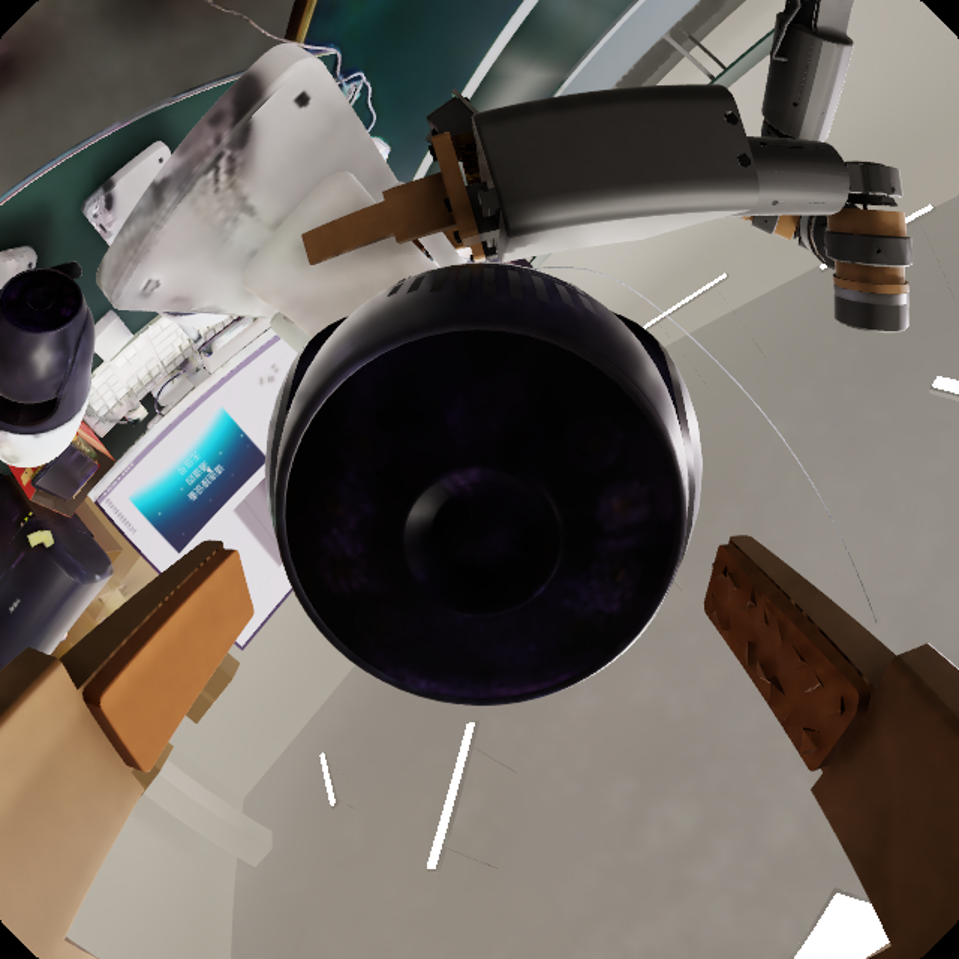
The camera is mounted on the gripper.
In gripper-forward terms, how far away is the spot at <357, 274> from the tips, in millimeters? 127 mm
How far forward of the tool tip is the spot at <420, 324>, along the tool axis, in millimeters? 11 mm
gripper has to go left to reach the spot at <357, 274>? yes
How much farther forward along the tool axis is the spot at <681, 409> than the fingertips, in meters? 0.023 m
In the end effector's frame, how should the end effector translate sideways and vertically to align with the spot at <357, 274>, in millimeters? left by 49 mm; up by 61 mm
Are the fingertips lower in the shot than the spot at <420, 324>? yes
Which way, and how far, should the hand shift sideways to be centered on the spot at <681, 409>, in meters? right by 0.038 m
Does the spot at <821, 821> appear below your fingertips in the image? yes
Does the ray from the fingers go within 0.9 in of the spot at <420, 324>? no
